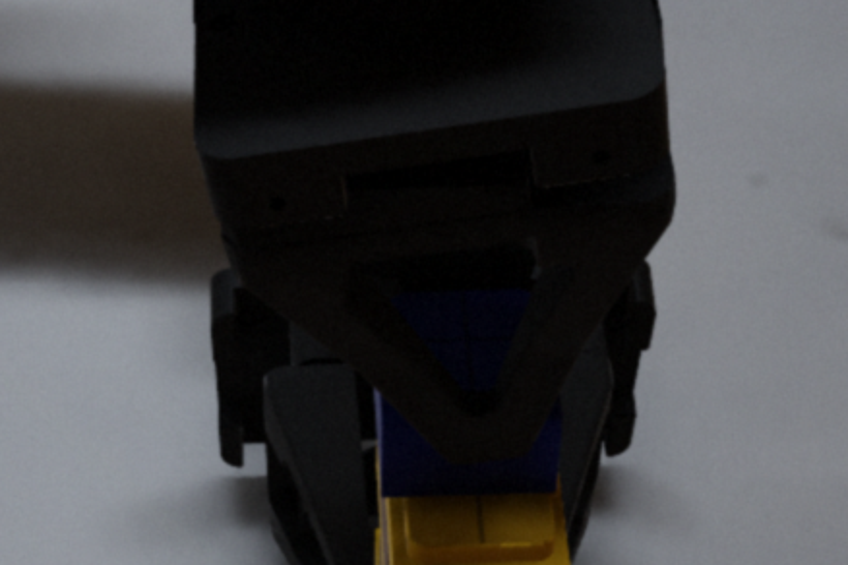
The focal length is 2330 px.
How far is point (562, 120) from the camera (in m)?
0.314
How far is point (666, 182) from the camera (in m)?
0.343
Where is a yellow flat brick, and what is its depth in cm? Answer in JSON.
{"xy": [510, 538], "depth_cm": 41.4}
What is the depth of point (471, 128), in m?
0.314
